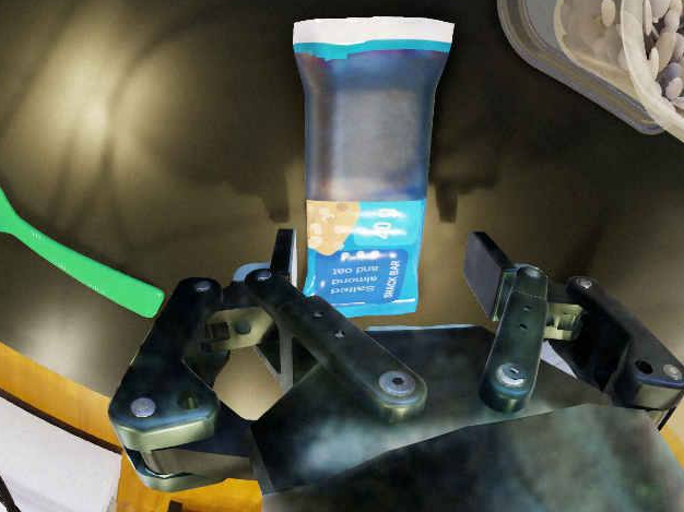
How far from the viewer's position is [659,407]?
0.075 m

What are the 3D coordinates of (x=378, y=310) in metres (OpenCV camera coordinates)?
(0.019, 0.028, 0.203)

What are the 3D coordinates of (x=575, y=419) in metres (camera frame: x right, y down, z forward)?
(0.028, 0.020, 0.040)

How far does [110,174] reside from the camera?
0.552ft

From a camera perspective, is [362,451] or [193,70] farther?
[193,70]

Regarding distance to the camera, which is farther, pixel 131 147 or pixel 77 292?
pixel 77 292

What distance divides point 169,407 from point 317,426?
0.029 m

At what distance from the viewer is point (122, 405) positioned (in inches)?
2.70

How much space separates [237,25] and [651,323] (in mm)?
337

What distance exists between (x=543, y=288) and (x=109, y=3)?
204 millimetres

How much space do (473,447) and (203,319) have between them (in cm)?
8.2

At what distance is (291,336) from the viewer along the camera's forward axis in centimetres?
9.7

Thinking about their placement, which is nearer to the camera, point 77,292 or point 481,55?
point 481,55

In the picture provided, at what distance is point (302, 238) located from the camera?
19.1 centimetres

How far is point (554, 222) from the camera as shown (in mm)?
196

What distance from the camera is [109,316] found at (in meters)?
0.208

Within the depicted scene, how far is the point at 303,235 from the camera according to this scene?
190 millimetres

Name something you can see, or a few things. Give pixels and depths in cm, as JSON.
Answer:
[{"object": "blue snack packet", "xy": [381, 106], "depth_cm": 14.9}]
